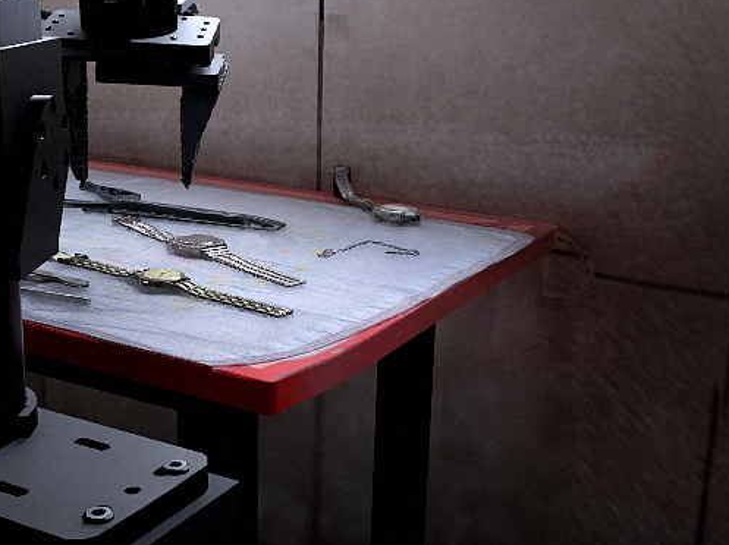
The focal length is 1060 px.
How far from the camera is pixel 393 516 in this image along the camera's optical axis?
90.3 cm

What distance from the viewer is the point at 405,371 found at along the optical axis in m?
0.866

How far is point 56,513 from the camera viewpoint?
1.083ft

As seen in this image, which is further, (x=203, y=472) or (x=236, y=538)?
(x=236, y=538)

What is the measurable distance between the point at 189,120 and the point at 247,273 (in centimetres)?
10.8

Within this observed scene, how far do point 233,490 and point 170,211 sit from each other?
0.468m

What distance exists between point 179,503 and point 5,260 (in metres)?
0.099

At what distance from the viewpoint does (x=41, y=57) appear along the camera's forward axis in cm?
37.7

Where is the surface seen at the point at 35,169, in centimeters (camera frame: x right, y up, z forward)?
(-11.2, 3.5, 35.8)

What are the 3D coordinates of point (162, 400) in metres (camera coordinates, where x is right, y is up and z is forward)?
(-0.123, -0.078, 0.644)

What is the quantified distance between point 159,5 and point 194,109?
6.2 cm

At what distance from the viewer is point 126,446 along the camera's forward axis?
1.242ft

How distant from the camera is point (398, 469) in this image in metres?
0.891

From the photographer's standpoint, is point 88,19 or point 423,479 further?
point 423,479

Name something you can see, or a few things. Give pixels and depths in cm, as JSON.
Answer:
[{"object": "small gold tone wristwatch", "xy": [147, 277], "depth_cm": 63.6}, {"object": "silver wristwatch", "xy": [188, 248], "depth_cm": 71.3}]

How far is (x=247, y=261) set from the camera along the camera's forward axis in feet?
2.291

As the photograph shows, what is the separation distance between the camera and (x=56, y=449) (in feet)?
1.228

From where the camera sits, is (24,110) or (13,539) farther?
(24,110)
